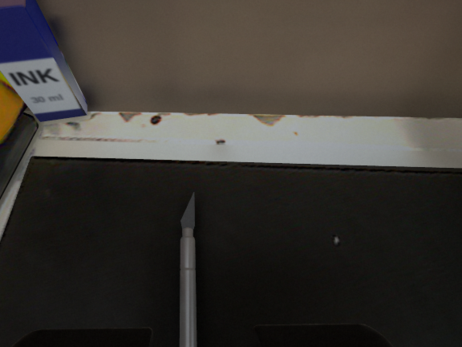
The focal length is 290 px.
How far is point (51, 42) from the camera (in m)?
0.194
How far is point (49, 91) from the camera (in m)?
0.220
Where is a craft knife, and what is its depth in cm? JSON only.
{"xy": [188, 251], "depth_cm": 15.9}
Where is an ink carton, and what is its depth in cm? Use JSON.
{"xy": [46, 95], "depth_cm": 22.3}
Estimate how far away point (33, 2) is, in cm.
17.5
